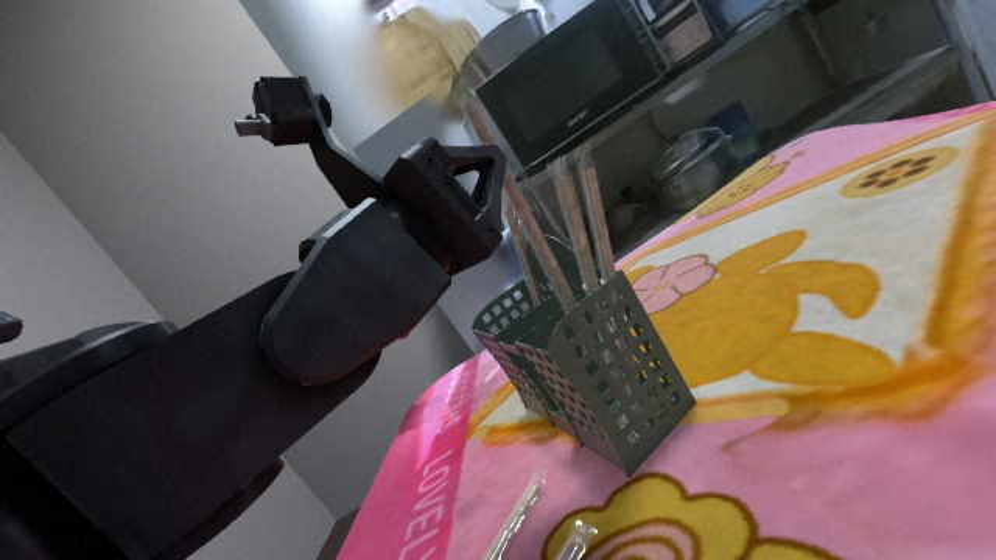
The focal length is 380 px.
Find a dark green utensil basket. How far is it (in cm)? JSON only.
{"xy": [587, 411], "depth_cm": 27.6}
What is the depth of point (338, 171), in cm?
20.9
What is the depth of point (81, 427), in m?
0.117
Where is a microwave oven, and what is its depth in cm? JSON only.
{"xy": [557, 67], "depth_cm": 105.5}
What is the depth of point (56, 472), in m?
0.118
